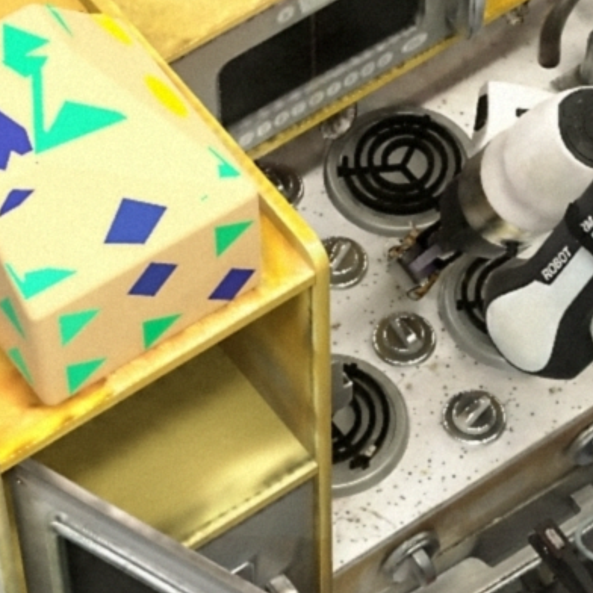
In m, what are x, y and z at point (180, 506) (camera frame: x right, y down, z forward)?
(-0.086, 0.156, 2.452)

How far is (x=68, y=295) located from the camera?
2.108m

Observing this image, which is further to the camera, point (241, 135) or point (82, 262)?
point (241, 135)

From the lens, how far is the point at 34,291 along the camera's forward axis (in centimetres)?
209.8

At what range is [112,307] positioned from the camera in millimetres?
2146

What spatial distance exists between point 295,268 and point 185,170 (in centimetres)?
15.6

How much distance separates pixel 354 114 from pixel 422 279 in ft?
0.778

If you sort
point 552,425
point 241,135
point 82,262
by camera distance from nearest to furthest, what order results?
point 82,262
point 241,135
point 552,425

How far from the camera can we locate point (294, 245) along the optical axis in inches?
89.16

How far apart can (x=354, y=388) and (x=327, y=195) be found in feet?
0.684

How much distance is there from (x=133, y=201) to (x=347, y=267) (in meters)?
0.676

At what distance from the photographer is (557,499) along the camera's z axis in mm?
2807

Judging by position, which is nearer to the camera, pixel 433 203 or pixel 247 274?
pixel 247 274

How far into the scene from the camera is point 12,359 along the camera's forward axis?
7.235ft

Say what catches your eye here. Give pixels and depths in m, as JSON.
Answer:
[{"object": "patterned block", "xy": [94, 136], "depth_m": 2.116}, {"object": "oven knob", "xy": [424, 554], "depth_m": 2.673}, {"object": "silver-grey door", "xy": [106, 569], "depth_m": 2.236}]

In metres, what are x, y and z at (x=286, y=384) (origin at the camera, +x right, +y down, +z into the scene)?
(-0.007, 0.066, 2.438)

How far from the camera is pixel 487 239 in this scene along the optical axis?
8.393ft

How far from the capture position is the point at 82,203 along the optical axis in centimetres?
210.5
